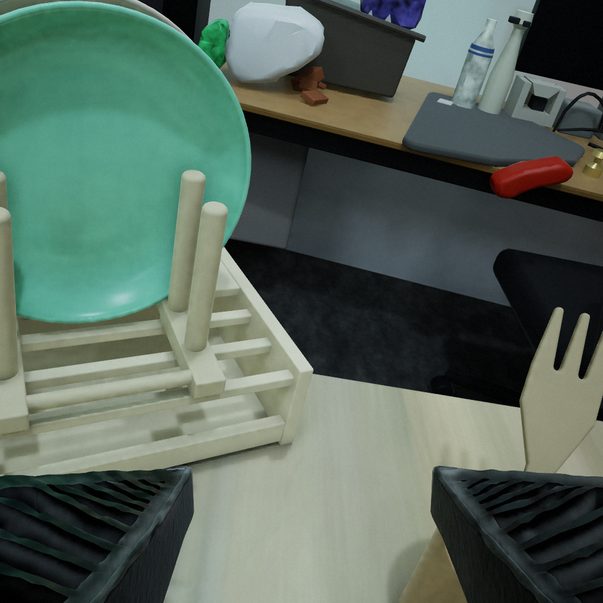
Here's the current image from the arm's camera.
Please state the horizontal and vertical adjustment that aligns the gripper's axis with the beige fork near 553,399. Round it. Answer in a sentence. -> Shift 0.08 meters right and 0.02 meters down.
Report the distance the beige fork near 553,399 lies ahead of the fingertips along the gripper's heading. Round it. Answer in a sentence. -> That'd be 0.08 meters.
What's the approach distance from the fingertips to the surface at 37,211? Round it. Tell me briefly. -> 0.12 meters ahead.
